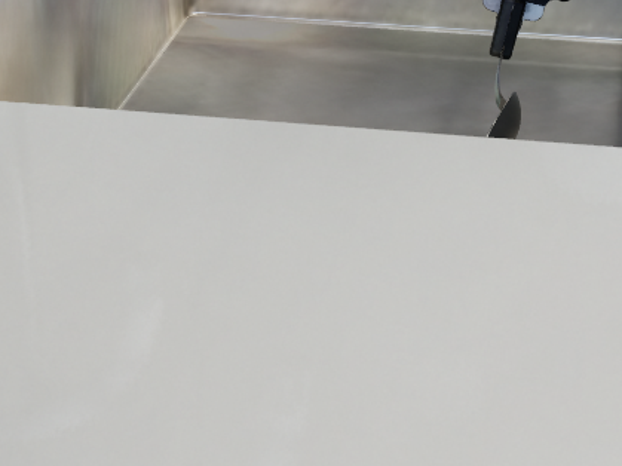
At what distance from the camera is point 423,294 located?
0.569 m

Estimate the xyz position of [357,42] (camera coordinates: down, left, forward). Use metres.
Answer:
(-0.135, -0.033, 1.251)

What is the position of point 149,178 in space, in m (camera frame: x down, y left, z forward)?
(-0.020, 0.059, 0.648)

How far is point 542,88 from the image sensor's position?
3.860 feet

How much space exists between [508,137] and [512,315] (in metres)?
0.435

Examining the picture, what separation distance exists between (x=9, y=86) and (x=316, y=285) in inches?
15.99

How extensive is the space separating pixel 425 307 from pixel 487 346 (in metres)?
0.030

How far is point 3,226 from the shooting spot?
614mm

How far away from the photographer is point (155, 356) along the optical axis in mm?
535

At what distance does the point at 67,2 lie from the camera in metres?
1.018

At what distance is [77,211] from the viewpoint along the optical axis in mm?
624

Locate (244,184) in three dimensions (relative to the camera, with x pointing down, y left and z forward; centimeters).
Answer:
(-1.8, 2.4, 64.4)

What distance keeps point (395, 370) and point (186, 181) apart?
0.150 meters

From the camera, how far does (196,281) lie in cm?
57.8

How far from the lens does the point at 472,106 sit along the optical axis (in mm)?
1151

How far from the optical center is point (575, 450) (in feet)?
1.606
